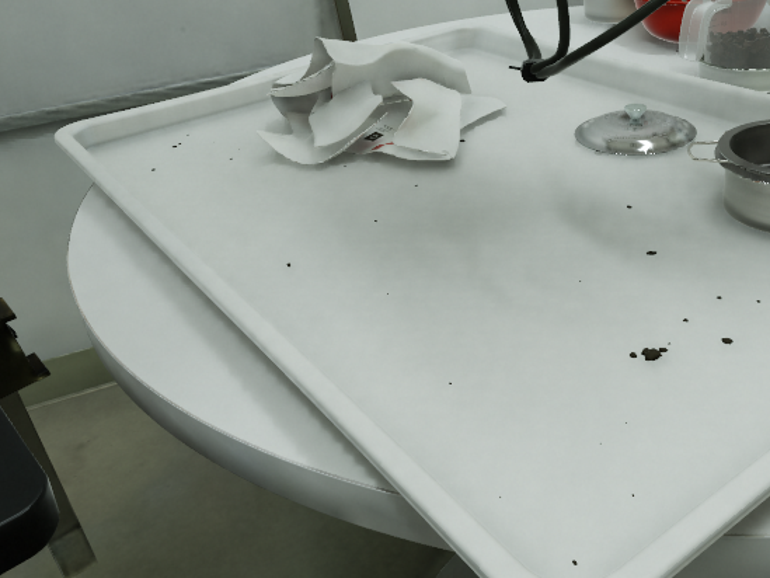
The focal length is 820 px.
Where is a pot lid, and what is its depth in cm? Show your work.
Pixel: (600, 135)
Opposite edges: (575, 129), (696, 129)
Span in the image = 696 - 575 = 121 px
True span ~ 9.6 cm
Distance = focal length * true span / span in the image = 820 * 9.6 / 121 = 65.1 cm
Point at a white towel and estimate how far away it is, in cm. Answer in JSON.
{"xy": [417, 122], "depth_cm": 65.0}
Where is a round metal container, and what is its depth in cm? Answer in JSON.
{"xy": [765, 208], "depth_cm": 49.2}
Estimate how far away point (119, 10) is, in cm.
136.3
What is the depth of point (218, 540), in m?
1.267
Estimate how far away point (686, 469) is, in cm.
33.3
